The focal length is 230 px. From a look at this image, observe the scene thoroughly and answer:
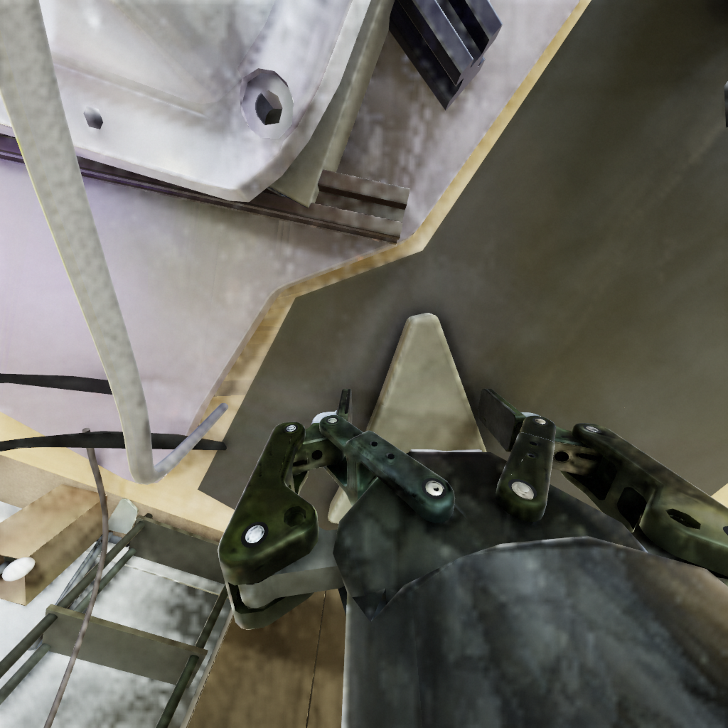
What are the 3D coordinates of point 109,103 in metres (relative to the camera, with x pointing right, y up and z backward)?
(-0.080, 0.082, -0.072)

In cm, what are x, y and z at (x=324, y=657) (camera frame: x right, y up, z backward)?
(-17.2, -127.9, -100.0)

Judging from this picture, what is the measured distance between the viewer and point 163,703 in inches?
38.04

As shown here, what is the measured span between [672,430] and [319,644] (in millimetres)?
1539

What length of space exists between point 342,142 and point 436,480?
5.83 inches

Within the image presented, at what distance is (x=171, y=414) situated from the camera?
6.48 inches

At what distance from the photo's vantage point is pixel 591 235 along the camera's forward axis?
13.5 centimetres

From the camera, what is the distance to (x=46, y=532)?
3.293 feet

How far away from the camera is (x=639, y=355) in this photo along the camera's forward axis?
0.16 m

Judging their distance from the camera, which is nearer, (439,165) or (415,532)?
(415,532)

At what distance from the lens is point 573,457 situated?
0.10m

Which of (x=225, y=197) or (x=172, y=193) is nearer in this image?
(x=225, y=197)

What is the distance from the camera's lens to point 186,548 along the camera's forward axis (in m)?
1.25

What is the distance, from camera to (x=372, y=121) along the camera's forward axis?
4.38 inches

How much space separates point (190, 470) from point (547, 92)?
0.34 metres

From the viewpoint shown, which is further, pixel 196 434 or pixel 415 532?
pixel 196 434

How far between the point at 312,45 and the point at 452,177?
0.258ft

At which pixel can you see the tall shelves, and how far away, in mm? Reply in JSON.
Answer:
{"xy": [148, 648], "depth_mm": 914}
